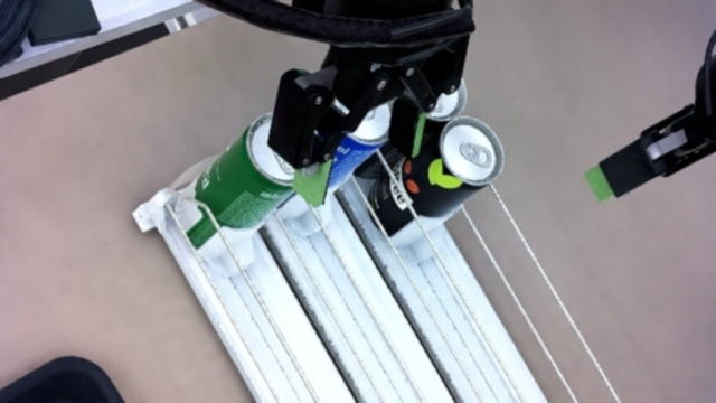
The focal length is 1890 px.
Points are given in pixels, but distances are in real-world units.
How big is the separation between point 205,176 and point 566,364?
0.349m

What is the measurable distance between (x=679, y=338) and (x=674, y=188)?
0.442ft

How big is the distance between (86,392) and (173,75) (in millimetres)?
265

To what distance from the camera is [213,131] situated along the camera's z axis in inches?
54.96

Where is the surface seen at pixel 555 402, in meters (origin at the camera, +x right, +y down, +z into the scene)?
(0.151, 0.154, 1.448)

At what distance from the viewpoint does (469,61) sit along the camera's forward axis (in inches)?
60.39

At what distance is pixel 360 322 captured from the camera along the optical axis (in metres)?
1.380

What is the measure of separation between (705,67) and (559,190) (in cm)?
36.2

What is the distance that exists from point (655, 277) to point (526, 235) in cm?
12.3

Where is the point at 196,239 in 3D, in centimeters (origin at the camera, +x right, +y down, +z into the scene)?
(-11.3, 2.6, 132.2)

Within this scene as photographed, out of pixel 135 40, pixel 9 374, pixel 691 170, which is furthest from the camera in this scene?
pixel 135 40

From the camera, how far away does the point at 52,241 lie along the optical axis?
130.3 centimetres

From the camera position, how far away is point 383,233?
54.59 inches

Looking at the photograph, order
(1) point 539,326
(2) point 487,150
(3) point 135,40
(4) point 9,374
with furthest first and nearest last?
1. (3) point 135,40
2. (1) point 539,326
3. (2) point 487,150
4. (4) point 9,374

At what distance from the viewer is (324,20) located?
1073mm

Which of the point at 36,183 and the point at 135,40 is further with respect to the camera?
the point at 135,40

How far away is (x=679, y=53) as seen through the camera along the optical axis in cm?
164.7

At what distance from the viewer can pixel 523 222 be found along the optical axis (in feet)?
4.915

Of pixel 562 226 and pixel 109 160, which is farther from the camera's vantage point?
pixel 562 226

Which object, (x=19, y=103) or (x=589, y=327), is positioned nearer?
(x=19, y=103)

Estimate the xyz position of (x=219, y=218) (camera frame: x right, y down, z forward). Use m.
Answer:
(-0.094, 0.012, 1.290)

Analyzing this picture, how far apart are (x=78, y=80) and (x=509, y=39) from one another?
1.270 ft

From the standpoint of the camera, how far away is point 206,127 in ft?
4.576
